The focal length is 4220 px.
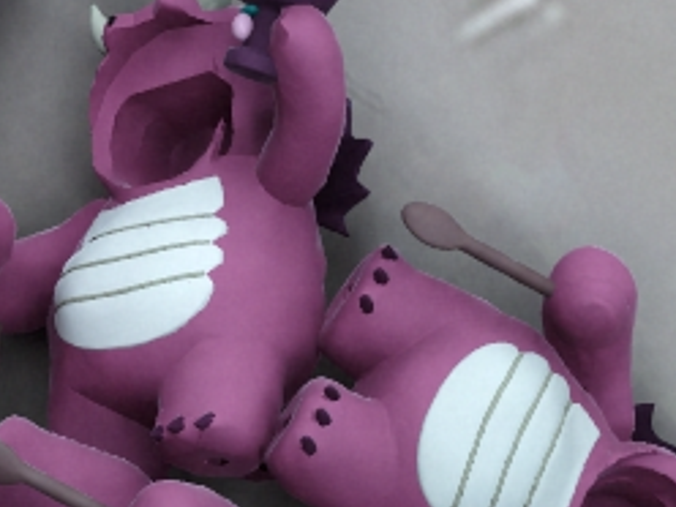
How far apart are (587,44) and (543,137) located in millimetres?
17

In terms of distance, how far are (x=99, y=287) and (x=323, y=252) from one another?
1.44 inches

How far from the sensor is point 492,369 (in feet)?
1.971

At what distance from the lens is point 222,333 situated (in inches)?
23.82

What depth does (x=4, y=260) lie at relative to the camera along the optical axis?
0.612 metres

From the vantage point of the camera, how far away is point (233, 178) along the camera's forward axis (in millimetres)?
616

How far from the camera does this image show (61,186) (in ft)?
2.128

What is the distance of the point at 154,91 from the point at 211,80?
0.033 ft

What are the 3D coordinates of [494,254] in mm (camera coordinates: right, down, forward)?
(22, 0, 607)

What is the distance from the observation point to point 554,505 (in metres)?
0.603

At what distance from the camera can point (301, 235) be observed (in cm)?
61.8

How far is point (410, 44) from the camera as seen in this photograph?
0.657 meters

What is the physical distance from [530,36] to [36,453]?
113mm

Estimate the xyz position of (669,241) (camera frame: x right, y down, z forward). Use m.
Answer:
(0.051, -0.002, 0.648)

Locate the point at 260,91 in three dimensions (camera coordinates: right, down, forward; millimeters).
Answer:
(-11, -24, 623)

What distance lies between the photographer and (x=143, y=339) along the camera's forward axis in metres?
0.605
